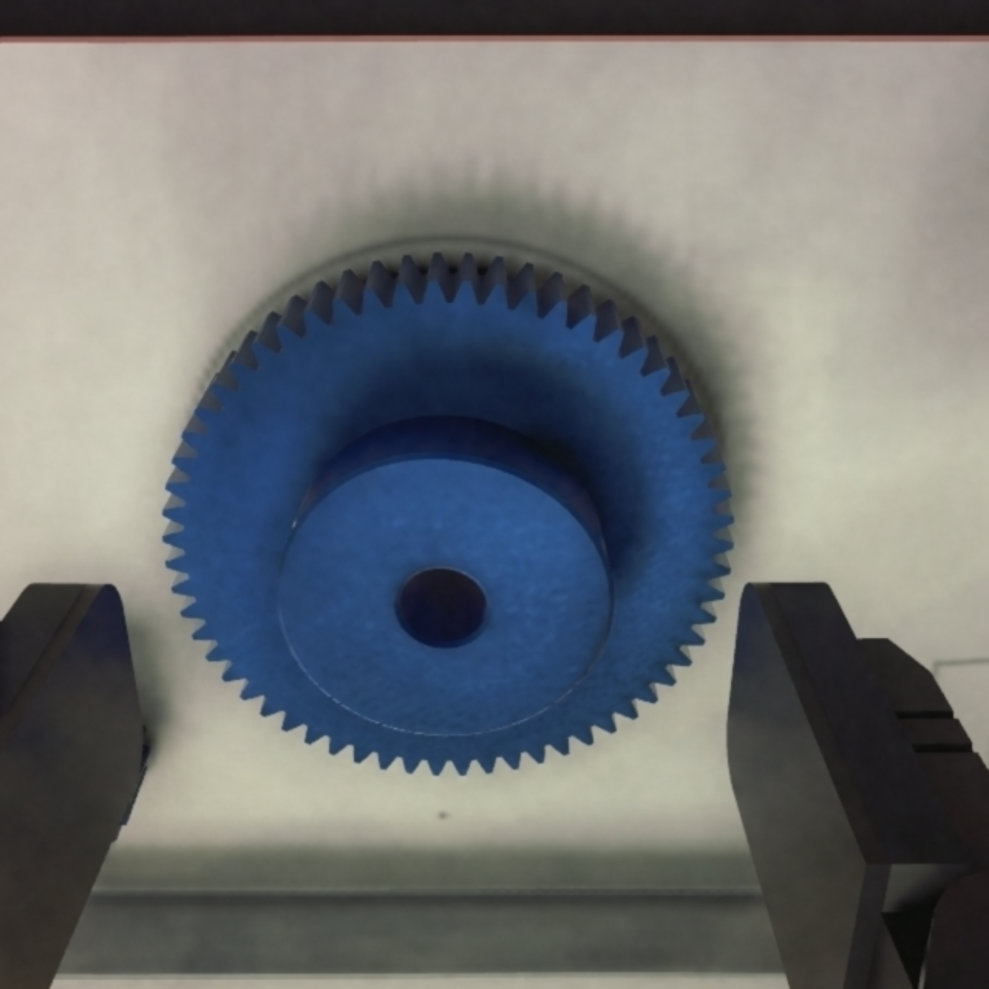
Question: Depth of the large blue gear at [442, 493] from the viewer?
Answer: Somewhere near 114 mm.

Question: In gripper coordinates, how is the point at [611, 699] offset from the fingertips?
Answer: 19 mm right, 19 mm down and 23 mm forward to reach the point at [611, 699].

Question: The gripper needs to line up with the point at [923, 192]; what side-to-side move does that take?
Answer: Around 50 mm right.

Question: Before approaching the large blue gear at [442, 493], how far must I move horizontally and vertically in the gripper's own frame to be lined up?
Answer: To center the large blue gear at [442, 493] on the tool axis, the gripper moves 1 mm right and 13 mm up.

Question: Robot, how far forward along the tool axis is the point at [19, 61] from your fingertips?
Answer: Something like 33 mm.

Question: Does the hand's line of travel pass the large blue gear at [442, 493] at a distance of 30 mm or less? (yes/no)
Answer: Yes

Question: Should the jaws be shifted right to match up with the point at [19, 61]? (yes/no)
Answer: No

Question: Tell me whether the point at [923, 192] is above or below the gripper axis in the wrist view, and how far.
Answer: Should be 38 mm up.

